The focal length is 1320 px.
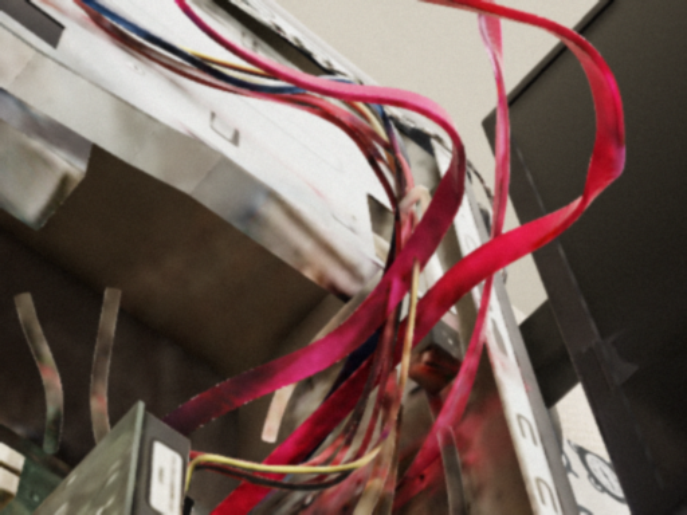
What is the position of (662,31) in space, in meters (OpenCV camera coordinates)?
(0.195, -0.138, 0.810)

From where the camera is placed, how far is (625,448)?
586 mm

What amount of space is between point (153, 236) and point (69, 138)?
0.499ft

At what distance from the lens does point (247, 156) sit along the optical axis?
1.210 ft

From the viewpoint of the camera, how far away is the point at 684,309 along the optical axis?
619 millimetres

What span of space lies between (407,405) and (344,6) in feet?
4.240

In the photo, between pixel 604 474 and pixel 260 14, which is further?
pixel 604 474

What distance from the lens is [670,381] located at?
594mm

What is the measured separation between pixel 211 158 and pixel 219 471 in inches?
3.45

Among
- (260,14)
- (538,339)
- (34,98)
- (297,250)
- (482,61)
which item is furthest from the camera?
(482,61)

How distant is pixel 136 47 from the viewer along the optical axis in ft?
1.195

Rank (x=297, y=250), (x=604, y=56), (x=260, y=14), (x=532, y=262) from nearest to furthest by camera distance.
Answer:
(x=297, y=250)
(x=260, y=14)
(x=604, y=56)
(x=532, y=262)

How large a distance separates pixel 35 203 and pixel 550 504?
15.2 centimetres

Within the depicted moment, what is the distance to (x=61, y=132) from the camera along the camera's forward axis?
35.3 centimetres

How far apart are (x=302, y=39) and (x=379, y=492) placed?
17.2 cm

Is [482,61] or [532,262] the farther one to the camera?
[532,262]

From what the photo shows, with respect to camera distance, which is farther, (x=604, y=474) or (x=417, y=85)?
(x=417, y=85)

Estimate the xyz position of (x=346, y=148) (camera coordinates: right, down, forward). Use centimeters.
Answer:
(0.1, -3.7, 44.3)

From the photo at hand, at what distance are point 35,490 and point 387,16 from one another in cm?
133.6

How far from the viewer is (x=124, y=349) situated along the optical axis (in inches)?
19.54

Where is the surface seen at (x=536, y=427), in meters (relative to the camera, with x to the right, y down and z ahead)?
(0.050, 0.044, 0.343)

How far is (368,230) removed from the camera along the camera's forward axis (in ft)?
1.295

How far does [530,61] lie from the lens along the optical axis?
5.507ft
